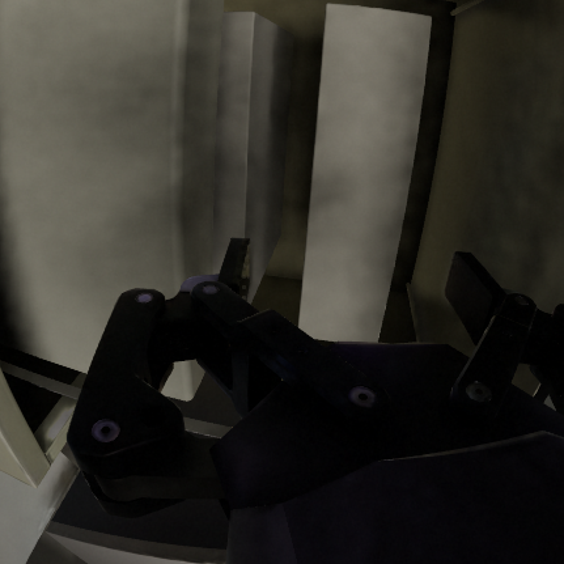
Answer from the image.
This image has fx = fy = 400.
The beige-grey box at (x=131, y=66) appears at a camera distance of 16.8 centimeters.
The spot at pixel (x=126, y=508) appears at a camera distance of 7.4 centimeters.
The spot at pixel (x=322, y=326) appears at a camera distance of 29.7 centimeters.
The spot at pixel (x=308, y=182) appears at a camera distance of 41.7 centimeters.
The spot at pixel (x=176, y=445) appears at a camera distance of 7.3 centimeters.
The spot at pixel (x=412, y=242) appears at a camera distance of 43.0 centimeters.
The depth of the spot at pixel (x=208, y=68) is 19.9 centimeters.
